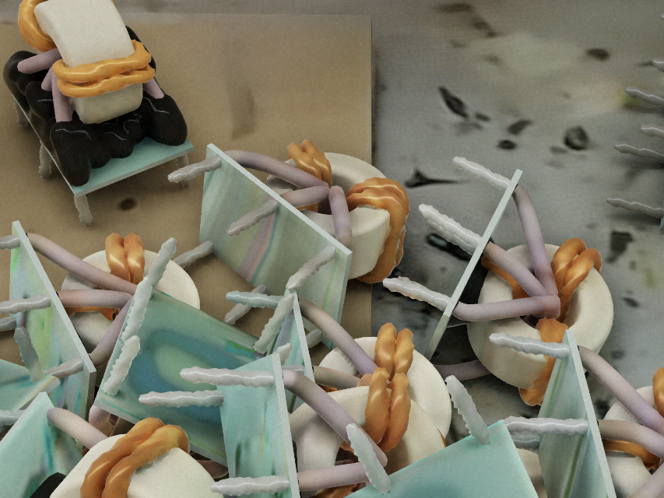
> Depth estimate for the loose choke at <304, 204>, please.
305 millimeters
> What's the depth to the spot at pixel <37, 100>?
318 millimeters
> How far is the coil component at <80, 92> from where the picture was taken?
305 millimeters
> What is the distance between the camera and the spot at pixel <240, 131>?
345 millimeters
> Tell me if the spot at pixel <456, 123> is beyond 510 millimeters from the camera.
no
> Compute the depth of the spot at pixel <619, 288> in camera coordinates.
322 millimeters
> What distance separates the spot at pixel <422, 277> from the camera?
323 millimeters
